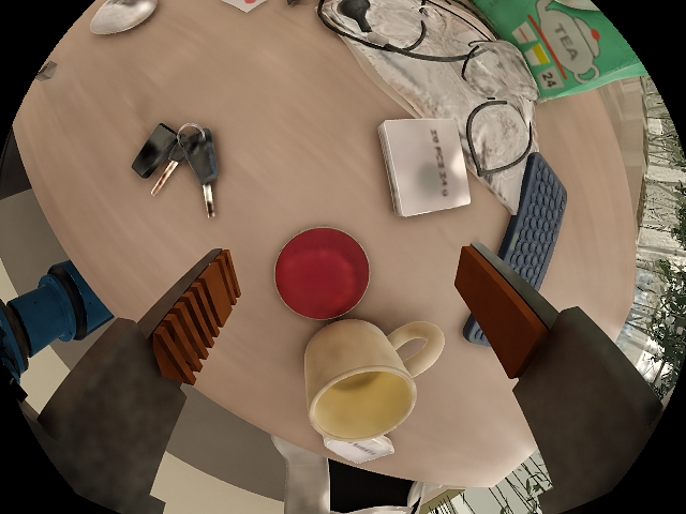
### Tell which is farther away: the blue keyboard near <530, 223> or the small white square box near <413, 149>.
the blue keyboard

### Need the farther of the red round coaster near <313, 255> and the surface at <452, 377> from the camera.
the surface at <452, 377>

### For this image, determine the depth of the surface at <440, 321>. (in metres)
0.27 metres

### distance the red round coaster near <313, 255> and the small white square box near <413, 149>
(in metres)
0.13 metres

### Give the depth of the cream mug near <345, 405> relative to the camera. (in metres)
0.22 metres

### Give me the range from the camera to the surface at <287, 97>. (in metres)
0.19 metres

